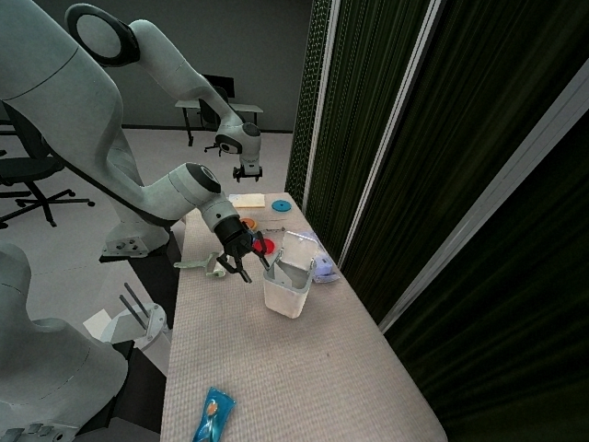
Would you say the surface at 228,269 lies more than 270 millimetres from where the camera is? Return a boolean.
true
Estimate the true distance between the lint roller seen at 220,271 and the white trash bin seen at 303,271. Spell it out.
three hundred six millimetres
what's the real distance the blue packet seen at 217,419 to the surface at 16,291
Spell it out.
four hundred twenty-four millimetres
